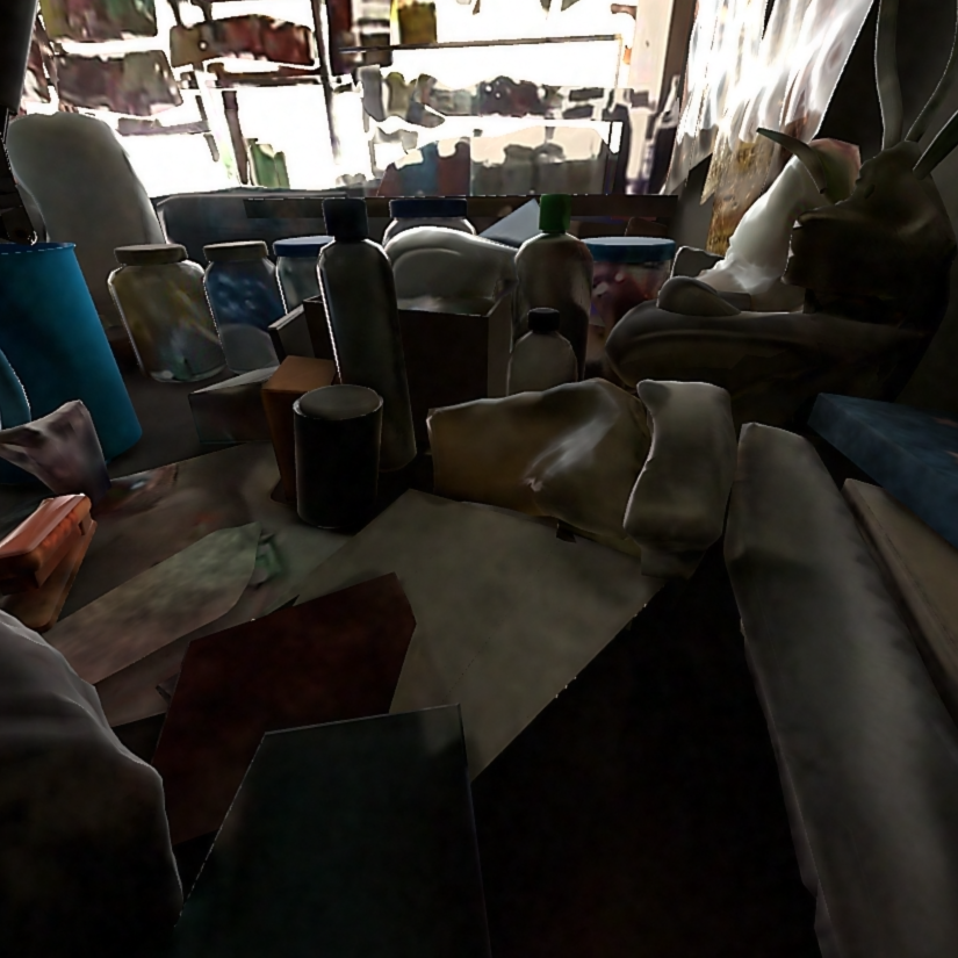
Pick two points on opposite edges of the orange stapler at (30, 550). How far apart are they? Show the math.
Physical size ≈ 4.5 cm
Opposite edges: (3, 539), (77, 571)
Apparent size = sqrt((77 - 3)^2 + (571 - 539)^2) = 81 px
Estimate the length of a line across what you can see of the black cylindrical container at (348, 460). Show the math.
Physical size ≈ 5.3 cm
Opposite edges: (296, 460), (379, 460)
Apparent size = 379 - 296 = 83 px
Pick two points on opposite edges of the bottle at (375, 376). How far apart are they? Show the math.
Physical size ≈ 17.4 cm
Opposite edges: (348, 236), (394, 470)
Apparent size = sqrt((394 - 348)^2 + (470 - 236)^2) = 238 px
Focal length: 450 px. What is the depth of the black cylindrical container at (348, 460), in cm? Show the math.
Distance from the camera = focal length * physical size / apparent size = 450 * 5.3 / 83 = 28.7 cm
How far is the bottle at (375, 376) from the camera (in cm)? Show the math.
Distance from the camera = focal length * physical size / apparent size = 450 * 17.4 / 238 = 32.9 cm
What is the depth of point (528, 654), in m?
0.189
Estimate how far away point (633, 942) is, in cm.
14.1
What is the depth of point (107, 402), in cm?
38.9
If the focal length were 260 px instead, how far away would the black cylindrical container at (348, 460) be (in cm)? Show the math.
Distance from the camera = focal length * physical size / apparent size = 260 * 5.3 / 83 = 16.6 cm
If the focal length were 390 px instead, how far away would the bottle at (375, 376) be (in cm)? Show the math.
Distance from the camera = focal length * physical size / apparent size = 390 * 17.4 / 238 = 28.5 cm
